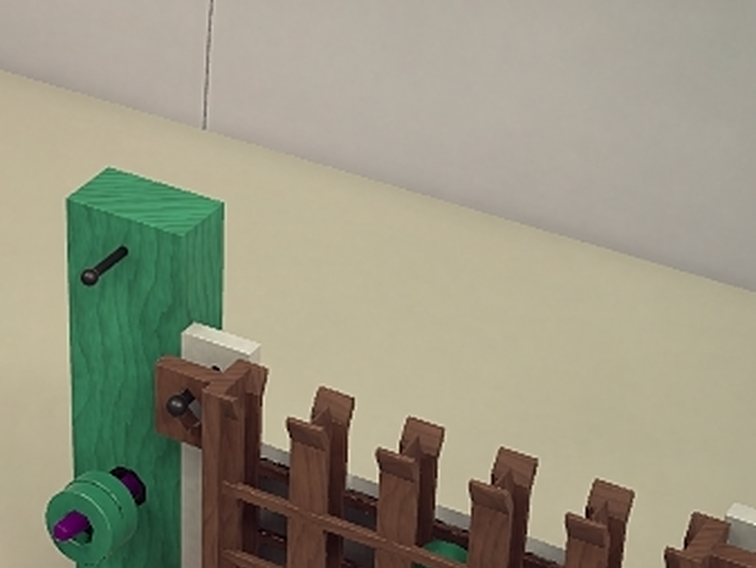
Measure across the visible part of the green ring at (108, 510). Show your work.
True size: about 3.0 cm
Opposite edges: (56, 495), (113, 552)
Size in the image = sqrt((113 - 56)^2 + (552 - 495)^2) = 81 px
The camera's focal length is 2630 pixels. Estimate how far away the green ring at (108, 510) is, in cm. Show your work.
Depth = focal length * true size / size in the image = 2630 * 3.0 / 81 = 97.4 cm
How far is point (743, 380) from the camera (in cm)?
129.6
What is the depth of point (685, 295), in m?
1.363
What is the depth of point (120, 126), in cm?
151.6
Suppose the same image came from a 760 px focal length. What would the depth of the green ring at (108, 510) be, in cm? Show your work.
Depth = focal length * true size / size in the image = 760 * 3.0 / 81 = 28.1 cm
